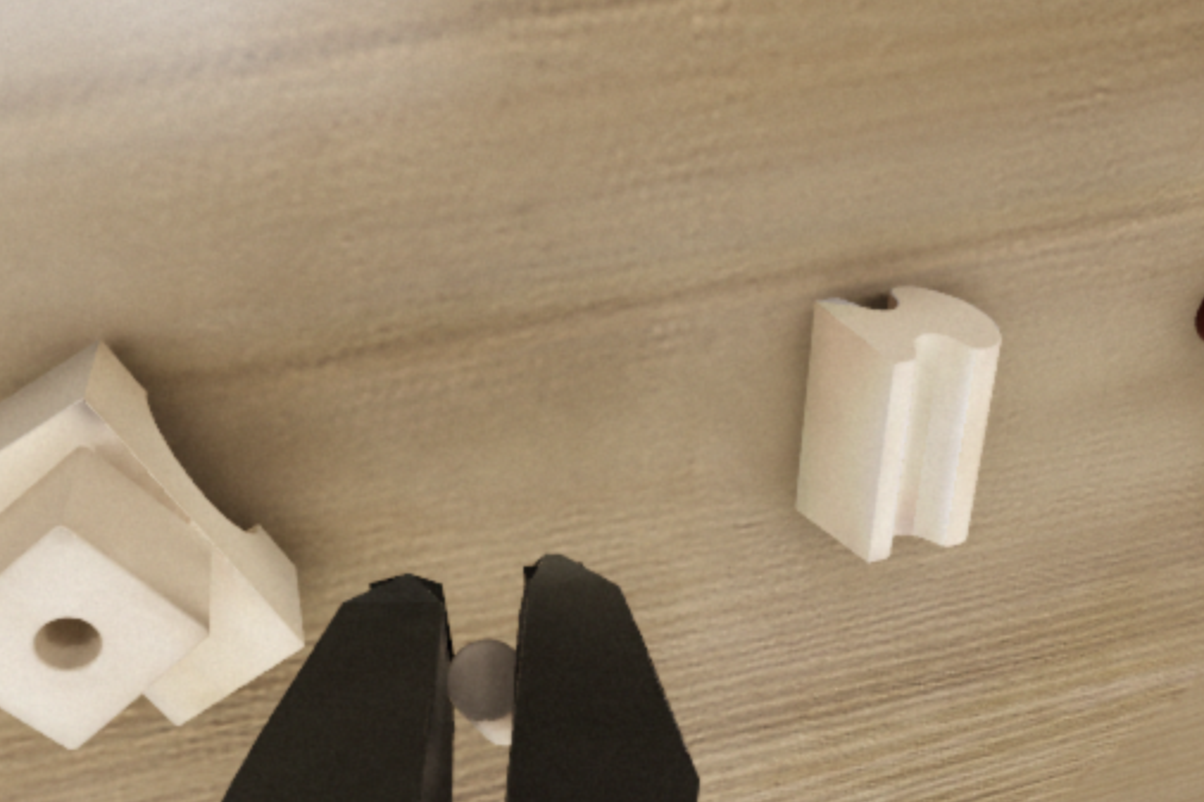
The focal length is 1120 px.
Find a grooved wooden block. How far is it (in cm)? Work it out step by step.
Pixel: (917, 453)
Edges: (885, 559), (911, 286)
Apparent span = sqrt((911 - 885)**2 + (559 - 286)**2) = 274 px
Physical span ~ 6.1 cm
Depth = focal length * physical span / apparent span = 1120 * 6.1 / 274 = 24.9 cm
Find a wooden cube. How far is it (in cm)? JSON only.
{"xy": [32, 646], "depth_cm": 16.8}
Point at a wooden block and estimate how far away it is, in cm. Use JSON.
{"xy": [5, 467], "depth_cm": 18.6}
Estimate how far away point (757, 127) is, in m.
0.228
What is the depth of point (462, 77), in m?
0.208
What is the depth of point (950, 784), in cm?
33.0
